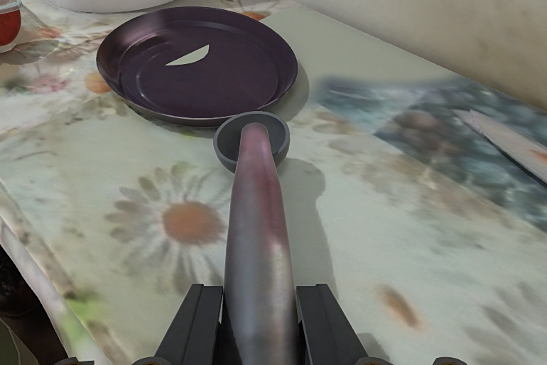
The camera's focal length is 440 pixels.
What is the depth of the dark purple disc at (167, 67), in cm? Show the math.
True size ≈ 15.1 cm
Edge pixels: (97, 67), (298, 67)
Size in pixels = 298 − 97 = 201 px
Distance from the camera = focal length × true size / size in pixels = 440 × 15.1 / 201 = 33.1 cm
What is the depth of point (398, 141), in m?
0.285
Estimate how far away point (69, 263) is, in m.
0.220
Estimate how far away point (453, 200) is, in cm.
24.9
